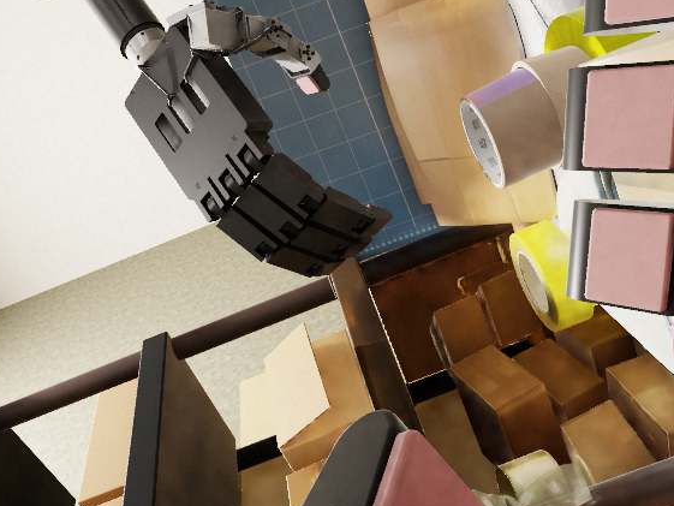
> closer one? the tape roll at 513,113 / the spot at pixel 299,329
the tape roll at 513,113
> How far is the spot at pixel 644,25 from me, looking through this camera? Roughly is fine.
0.15 meters
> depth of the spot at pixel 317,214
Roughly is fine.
0.59 meters
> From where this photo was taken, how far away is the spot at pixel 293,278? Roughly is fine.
1.72 meters
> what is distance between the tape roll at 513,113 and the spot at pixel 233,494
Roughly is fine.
0.77 meters
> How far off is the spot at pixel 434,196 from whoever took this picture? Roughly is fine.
0.94 meters
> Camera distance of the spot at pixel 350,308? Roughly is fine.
0.90 meters
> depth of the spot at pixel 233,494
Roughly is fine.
1.02 meters
